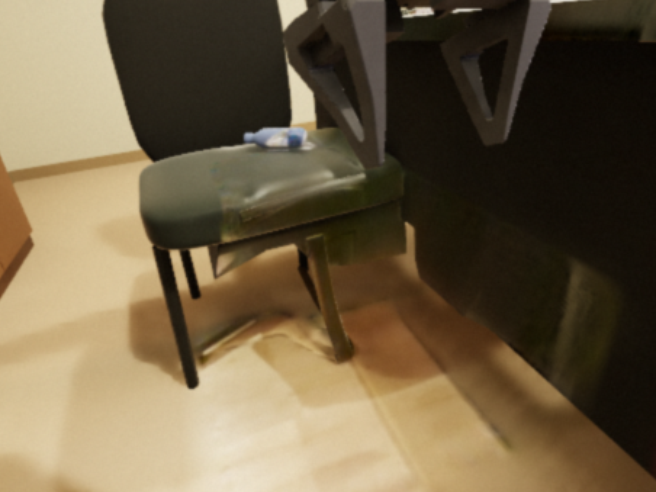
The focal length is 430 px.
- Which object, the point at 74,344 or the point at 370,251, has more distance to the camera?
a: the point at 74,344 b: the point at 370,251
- a
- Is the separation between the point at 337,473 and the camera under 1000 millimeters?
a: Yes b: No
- a
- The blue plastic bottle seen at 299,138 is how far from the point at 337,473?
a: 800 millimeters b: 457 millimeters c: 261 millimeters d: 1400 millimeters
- a
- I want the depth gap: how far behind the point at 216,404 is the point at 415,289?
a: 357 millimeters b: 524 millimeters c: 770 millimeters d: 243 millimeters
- a
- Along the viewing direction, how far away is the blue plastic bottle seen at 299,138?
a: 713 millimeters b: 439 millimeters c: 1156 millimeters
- c
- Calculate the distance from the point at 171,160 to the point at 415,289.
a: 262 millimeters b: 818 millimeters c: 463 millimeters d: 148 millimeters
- b
